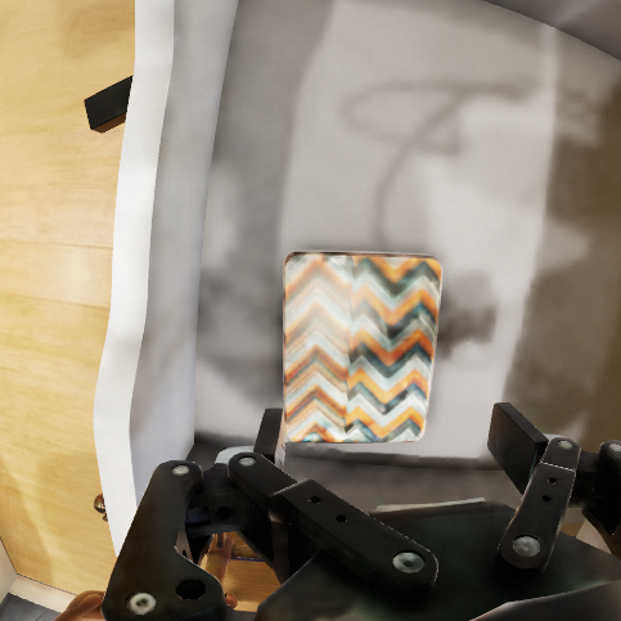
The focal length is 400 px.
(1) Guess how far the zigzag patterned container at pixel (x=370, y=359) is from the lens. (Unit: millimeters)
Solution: about 205 millimeters
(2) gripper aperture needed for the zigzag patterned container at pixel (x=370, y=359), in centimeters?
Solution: about 8.0 centimeters
